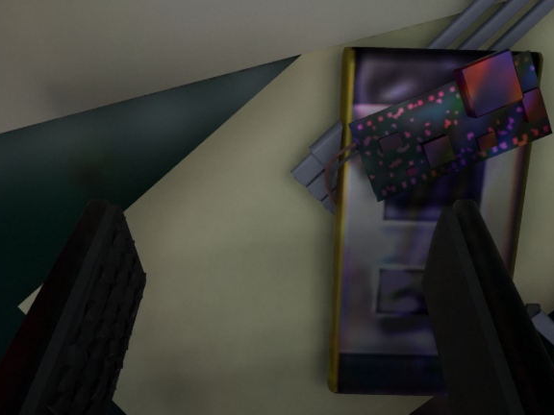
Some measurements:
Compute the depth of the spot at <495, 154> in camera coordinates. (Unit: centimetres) 13.1cm.
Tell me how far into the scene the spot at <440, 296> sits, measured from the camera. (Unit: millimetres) Roughly 93mm from the viewpoint.
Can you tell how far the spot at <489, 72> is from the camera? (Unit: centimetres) 12.0cm.
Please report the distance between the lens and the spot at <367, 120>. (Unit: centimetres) Looks like 13.0cm.
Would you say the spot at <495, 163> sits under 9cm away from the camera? no
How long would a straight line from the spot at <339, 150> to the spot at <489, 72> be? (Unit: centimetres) Around 4.5cm.
